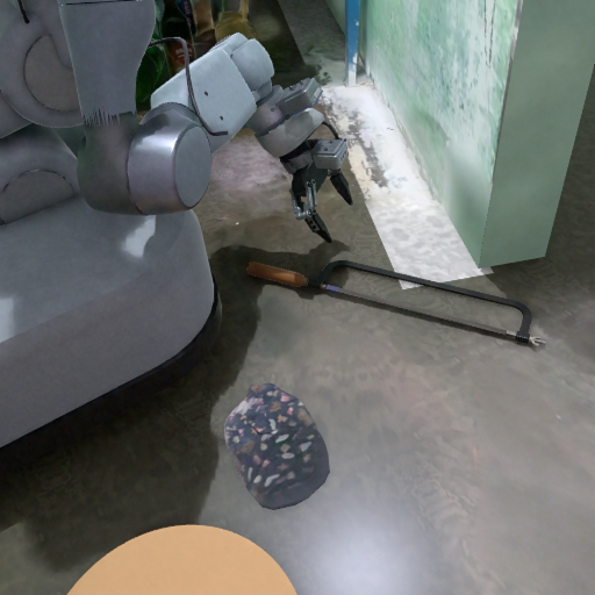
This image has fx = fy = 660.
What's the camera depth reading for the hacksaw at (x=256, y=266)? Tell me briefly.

1.141m from the camera.

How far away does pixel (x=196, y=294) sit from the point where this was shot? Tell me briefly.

That's 0.904m.

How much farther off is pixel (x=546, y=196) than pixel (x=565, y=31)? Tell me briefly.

By about 0.192m.

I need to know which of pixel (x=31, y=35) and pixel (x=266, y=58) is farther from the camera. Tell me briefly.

Farther: pixel (x=266, y=58)

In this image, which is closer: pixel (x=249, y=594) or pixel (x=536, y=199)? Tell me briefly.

Pixel (x=249, y=594), it seems.

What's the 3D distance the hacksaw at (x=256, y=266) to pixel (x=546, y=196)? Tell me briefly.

0.487m

